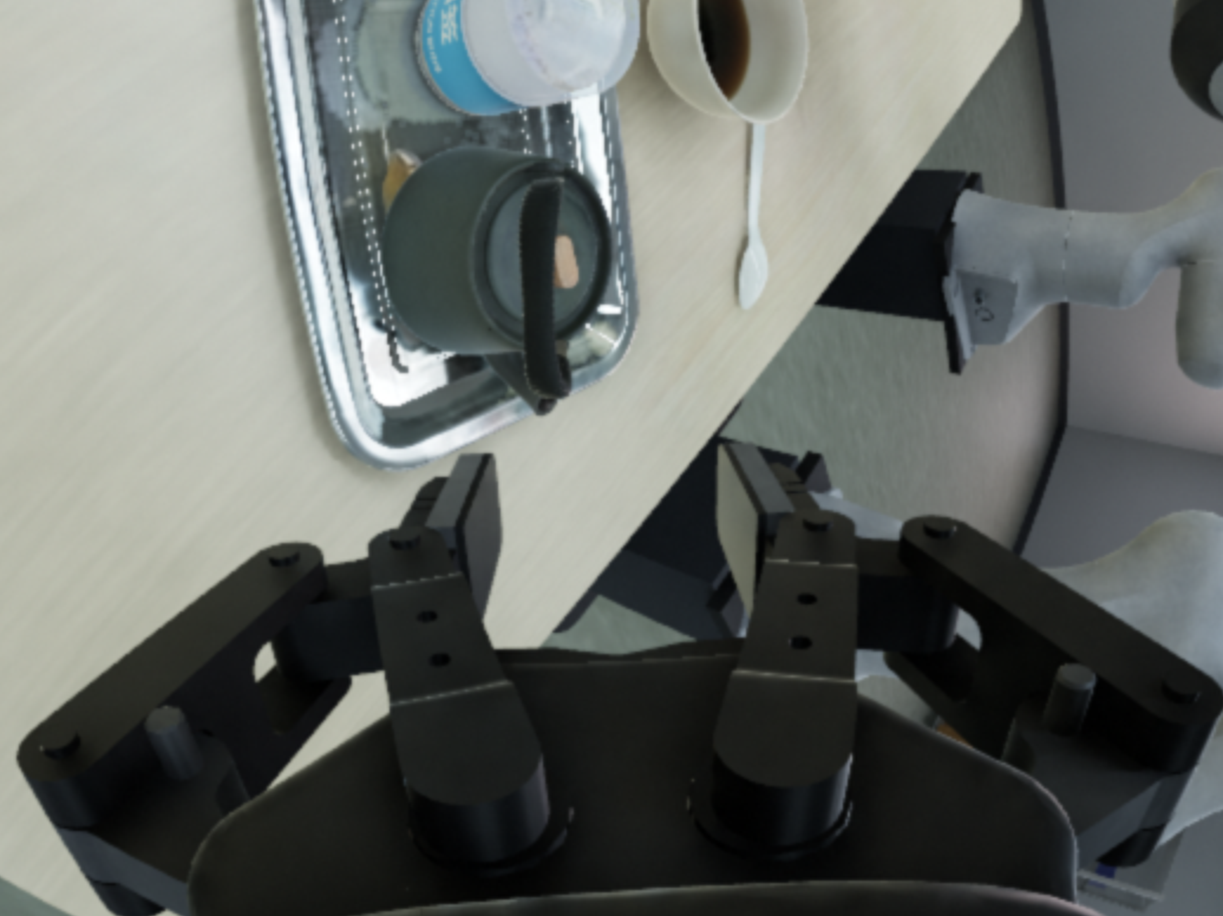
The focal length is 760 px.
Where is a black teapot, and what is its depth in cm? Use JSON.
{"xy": [416, 277], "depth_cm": 29.9}
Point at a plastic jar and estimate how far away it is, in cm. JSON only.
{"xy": [452, 57], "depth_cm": 28.8}
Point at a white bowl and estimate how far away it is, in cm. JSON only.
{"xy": [730, 36], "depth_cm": 44.2}
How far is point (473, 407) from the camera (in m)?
0.353
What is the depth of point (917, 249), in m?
0.850
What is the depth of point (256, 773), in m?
0.083
